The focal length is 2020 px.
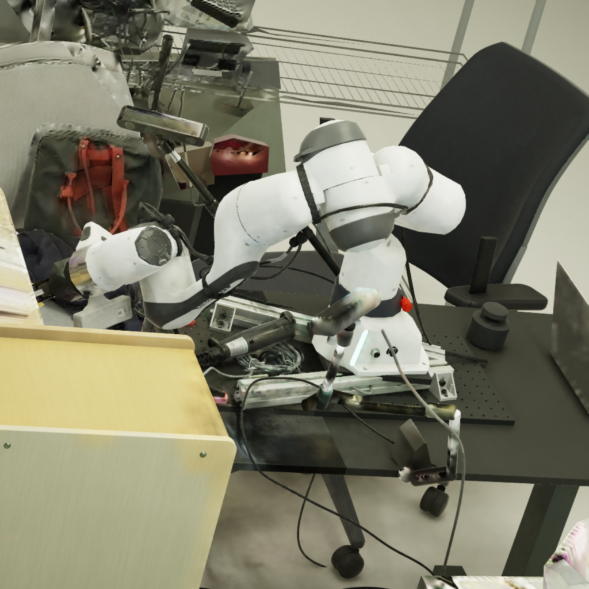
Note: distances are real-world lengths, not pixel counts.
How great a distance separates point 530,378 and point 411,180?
0.78m

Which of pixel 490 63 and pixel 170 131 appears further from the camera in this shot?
pixel 490 63

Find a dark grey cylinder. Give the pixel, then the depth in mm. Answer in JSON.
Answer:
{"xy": [492, 330], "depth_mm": 3990}

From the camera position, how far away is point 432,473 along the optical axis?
348.3 centimetres

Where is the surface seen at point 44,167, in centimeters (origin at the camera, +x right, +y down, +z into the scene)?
(-53.1, -27.0, 428.3)

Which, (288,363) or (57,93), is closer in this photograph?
(288,363)

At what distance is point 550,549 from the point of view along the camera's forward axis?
13.493ft

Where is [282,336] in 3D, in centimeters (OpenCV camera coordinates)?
(-2.3, 7.7, 374.0)

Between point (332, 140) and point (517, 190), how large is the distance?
1.26 meters

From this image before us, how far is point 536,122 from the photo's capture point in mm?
4460

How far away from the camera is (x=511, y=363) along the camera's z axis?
399.3cm

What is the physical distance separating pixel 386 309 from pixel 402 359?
0.12 metres

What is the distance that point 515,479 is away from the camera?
3.63 meters

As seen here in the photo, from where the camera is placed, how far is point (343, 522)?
175.65 inches

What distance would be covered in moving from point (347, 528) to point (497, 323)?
691mm

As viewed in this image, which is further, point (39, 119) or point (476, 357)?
point (39, 119)

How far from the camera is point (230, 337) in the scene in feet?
12.14

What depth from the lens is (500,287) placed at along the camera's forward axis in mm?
4348
